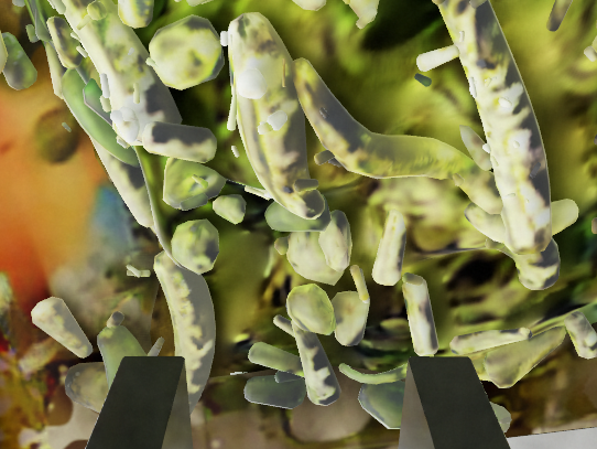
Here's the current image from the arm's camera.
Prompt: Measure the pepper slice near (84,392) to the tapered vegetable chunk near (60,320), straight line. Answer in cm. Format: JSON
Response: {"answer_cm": 3.1}

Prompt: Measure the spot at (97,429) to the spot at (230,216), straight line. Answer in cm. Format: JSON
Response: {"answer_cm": 14.6}

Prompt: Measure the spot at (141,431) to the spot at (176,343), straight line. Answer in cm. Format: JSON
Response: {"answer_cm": 18.6}

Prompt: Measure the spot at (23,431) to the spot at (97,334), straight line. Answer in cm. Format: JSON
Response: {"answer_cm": 5.6}

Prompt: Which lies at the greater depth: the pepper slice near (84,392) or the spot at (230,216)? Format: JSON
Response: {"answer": "pepper slice near (84,392)"}

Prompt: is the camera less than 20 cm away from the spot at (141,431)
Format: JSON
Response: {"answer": true}

